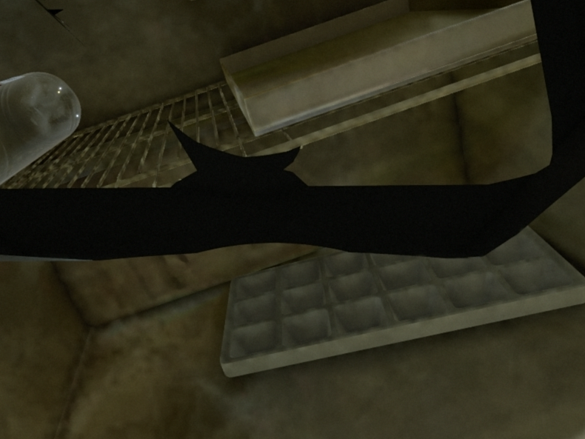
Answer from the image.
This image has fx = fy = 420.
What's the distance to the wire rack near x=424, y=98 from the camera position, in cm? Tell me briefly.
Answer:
From the lens, the wire rack near x=424, y=98 is about 17.3 cm away.
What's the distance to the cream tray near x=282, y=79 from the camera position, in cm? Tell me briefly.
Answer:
From the lens, the cream tray near x=282, y=79 is about 29.4 cm away.
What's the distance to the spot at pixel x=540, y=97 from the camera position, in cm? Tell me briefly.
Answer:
From the lens, the spot at pixel x=540, y=97 is about 30.3 cm away.
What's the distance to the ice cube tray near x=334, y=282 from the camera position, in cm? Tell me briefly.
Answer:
From the lens, the ice cube tray near x=334, y=282 is about 34.9 cm away.
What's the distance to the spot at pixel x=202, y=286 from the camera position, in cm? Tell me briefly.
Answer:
From the lens, the spot at pixel x=202, y=286 is about 42.1 cm away.
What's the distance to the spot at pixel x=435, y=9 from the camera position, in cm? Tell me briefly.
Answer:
From the lens, the spot at pixel x=435, y=9 is about 36.3 cm away.
